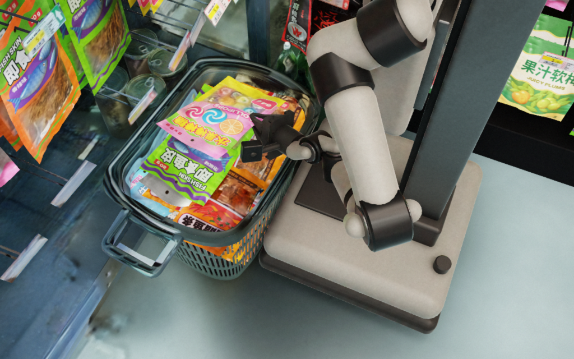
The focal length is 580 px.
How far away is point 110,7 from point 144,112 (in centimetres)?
36.9

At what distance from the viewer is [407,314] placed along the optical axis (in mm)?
1447

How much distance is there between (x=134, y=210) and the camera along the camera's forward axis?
124.6cm

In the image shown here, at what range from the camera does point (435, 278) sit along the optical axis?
1.404 m

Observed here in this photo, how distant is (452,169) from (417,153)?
8.0cm

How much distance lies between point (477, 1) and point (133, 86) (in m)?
0.944

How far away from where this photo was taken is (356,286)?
1425mm

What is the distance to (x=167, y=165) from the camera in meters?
1.367

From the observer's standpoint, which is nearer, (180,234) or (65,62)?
(65,62)

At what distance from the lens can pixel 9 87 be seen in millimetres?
969

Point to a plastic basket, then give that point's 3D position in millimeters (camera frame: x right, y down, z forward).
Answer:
(174, 101), at (-273, -189, 1411)

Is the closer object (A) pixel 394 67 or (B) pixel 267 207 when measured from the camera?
(A) pixel 394 67

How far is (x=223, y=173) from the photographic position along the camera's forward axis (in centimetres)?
134.7

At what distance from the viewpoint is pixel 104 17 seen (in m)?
1.171

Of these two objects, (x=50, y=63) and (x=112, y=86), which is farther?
(x=112, y=86)

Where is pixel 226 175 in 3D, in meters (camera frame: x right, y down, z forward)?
(-0.142, -0.009, 1.366)

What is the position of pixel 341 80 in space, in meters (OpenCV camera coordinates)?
(0.078, -0.143, 0.840)

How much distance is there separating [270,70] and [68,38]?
1.636 feet

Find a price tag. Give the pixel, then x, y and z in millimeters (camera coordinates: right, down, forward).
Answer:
(174, 61), at (-259, -272, 1338)

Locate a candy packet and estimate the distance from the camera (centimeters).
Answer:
[214,130], 122.9 centimeters
